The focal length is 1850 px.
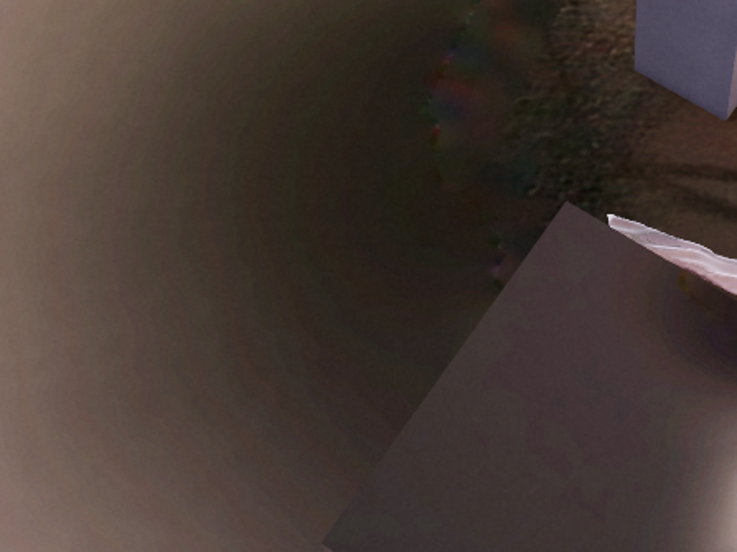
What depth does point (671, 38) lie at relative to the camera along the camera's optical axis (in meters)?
1.909

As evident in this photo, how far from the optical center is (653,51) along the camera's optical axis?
1960 millimetres

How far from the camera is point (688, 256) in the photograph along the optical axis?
1677 mm

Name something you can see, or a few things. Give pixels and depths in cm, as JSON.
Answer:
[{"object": "thin sheet", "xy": [706, 266], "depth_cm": 165.2}]

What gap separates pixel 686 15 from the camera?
1.848m

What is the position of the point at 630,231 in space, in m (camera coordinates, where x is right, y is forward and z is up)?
(0.246, 1.728, 0.042)

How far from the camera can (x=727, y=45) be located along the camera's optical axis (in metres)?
1.846

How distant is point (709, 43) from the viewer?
6.124ft

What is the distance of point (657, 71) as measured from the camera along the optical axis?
1995 millimetres

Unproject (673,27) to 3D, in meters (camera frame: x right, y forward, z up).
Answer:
(0.314, 1.886, 0.256)

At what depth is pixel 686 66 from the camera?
1.941 meters
